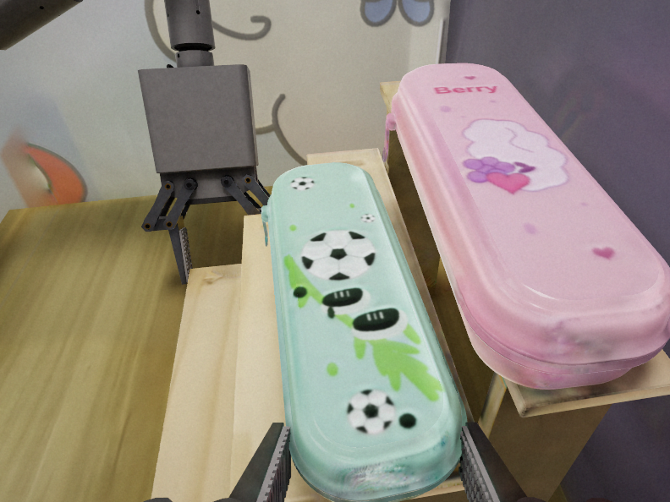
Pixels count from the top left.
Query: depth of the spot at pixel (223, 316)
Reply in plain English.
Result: The spot at pixel (223, 316) is at a depth of 44.3 cm.
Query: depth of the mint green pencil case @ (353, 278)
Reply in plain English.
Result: The mint green pencil case @ (353, 278) is at a depth of 24.1 cm.
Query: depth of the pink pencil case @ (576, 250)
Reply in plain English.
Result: The pink pencil case @ (576, 250) is at a depth of 16.3 cm.
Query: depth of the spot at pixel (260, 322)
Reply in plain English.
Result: The spot at pixel (260, 322) is at a depth of 35.7 cm.
